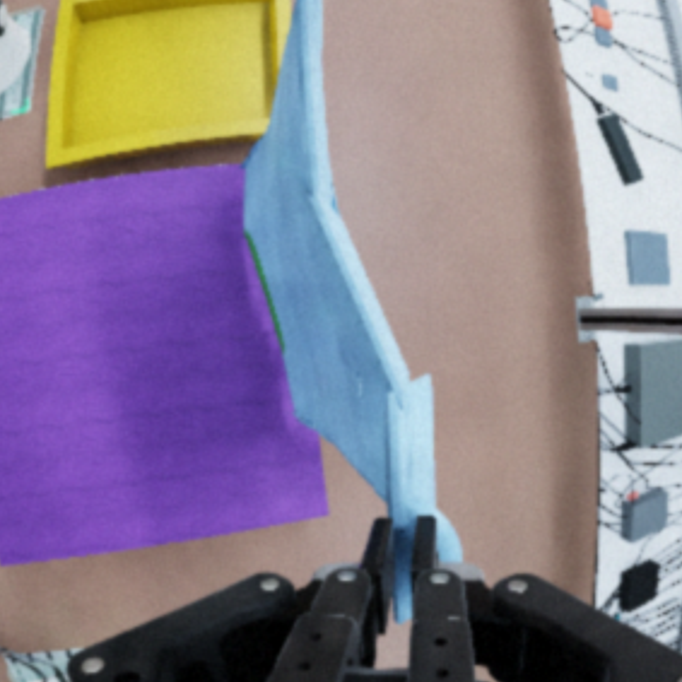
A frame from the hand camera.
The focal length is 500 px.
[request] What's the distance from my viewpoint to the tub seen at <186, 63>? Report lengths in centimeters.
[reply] 67.2 centimeters.
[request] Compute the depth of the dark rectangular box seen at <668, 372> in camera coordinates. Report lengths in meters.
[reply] 0.860 meters.
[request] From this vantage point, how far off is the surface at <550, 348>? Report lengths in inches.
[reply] 32.7 inches.
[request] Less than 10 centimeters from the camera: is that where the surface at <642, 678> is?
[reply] Yes.
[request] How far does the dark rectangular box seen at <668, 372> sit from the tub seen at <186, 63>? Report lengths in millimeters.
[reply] 1036 millimeters.
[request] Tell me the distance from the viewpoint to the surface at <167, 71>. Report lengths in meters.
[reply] 0.666 meters.
